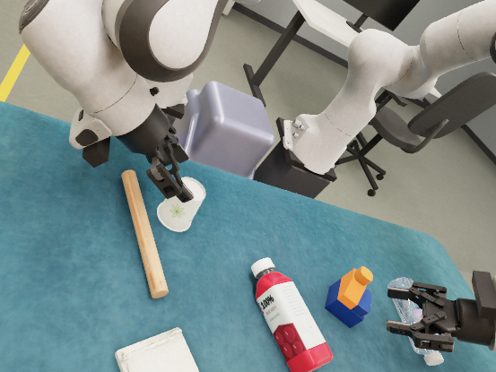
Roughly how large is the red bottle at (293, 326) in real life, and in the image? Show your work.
Physical span ≈ 17.7 cm
Endpoints: (264, 269), (315, 370)
Apparent span = √((315 - 264)² + (370 - 269)²) = 113 px
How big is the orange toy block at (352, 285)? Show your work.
Physical span ≈ 8.1 cm
Endpoints: (342, 302), (364, 267)
Apparent span = √((364 - 342)² + (302 - 267)²) = 41 px
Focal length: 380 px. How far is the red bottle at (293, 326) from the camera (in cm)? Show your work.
Depth = focal length × physical span / apparent span = 380 × 17.7 / 113 = 59.5 cm
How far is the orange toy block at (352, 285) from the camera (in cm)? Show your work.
Depth = focal length × physical span / apparent span = 380 × 8.1 / 41 = 75.1 cm
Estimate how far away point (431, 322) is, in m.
0.678
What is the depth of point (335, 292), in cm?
76.4
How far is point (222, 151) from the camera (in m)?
1.082
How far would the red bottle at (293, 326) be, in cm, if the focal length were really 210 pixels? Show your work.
Depth = focal length × physical span / apparent span = 210 × 17.7 / 113 = 32.9 cm
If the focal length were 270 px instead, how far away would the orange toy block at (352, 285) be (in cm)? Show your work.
Depth = focal length × physical span / apparent span = 270 × 8.1 / 41 = 53.3 cm
